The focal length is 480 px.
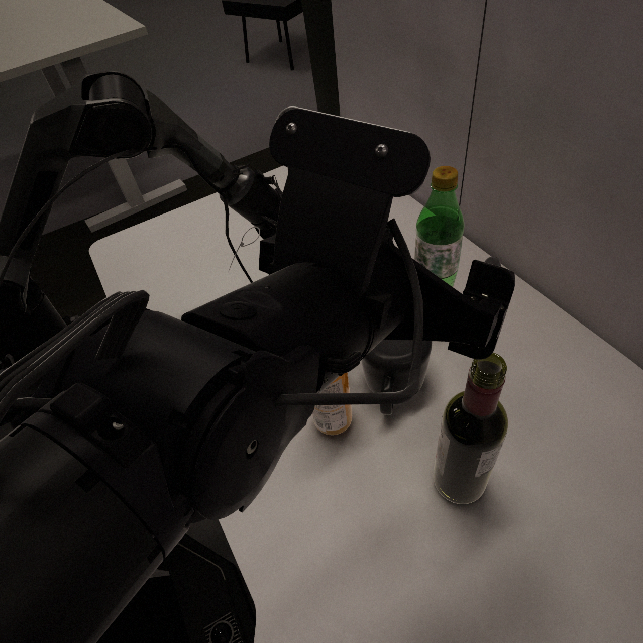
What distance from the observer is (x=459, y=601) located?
1.624 feet

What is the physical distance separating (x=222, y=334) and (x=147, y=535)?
7.0 cm

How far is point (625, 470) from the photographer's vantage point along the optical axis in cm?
56.4

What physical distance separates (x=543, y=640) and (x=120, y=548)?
0.505m

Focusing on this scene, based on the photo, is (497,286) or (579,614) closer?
(497,286)

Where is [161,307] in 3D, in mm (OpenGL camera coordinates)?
(-275, 25, -826)

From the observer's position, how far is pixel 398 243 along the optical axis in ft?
0.707

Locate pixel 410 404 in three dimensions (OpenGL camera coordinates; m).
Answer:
(0.120, -0.112, -0.651)

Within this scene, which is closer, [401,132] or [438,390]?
[401,132]

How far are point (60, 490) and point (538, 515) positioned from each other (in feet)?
1.820

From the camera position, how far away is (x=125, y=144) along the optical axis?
0.518m

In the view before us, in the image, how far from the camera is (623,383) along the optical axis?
2.096 feet

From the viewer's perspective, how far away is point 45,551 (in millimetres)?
108

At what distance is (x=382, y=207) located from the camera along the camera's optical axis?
0.204 m

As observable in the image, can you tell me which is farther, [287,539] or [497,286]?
[287,539]

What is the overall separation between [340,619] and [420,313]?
1.383ft

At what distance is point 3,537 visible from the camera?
4.18 inches
